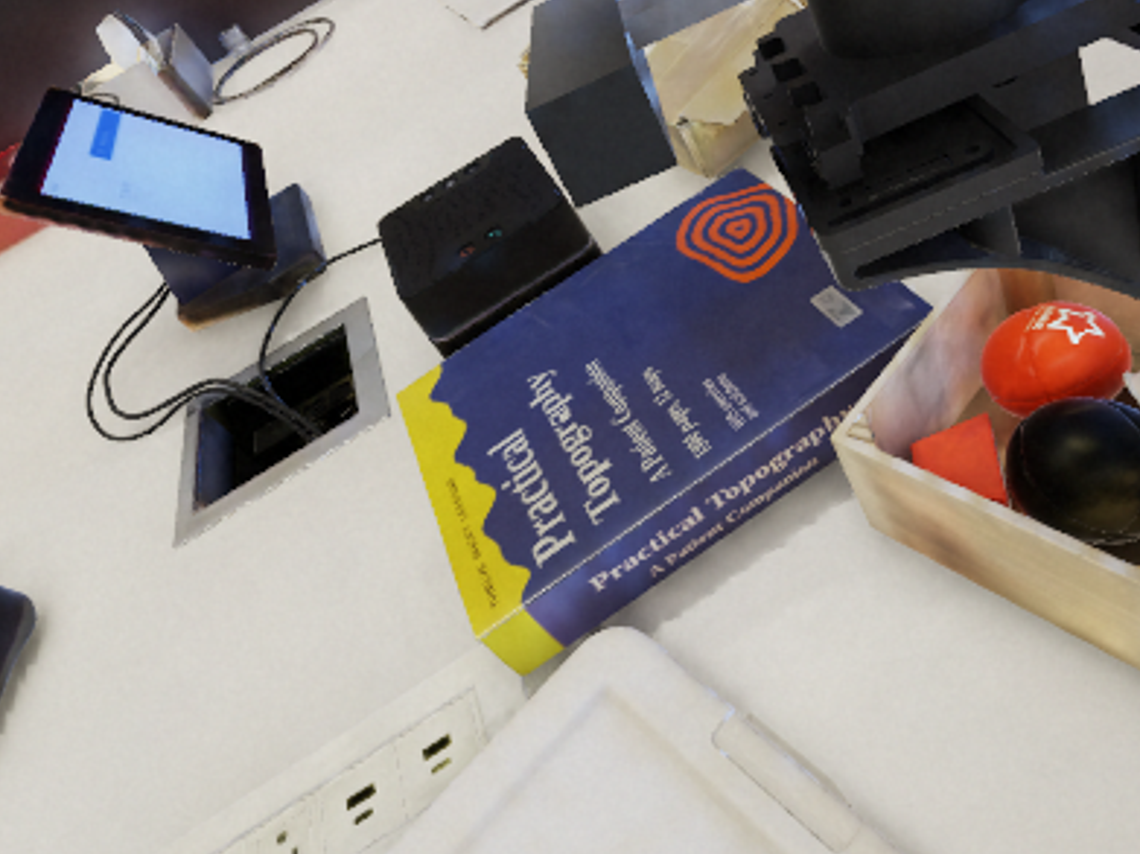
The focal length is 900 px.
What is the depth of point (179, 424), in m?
0.680
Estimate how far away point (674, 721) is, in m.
0.342
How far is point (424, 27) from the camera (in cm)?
112.2
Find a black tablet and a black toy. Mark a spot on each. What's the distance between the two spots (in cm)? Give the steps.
Black tablet: at (269, 243), depth ≈ 70.5 cm
Black toy: at (1126, 485), depth ≈ 30.2 cm
Gap in the image plane ≈ 47.1 cm
Depth gap = 70.5 - 30.2 = 40.3 cm
Straight-line distance = √(gap in the image plane² + depth gap²) = √(47.1² + 40.3²) = 62.0 cm
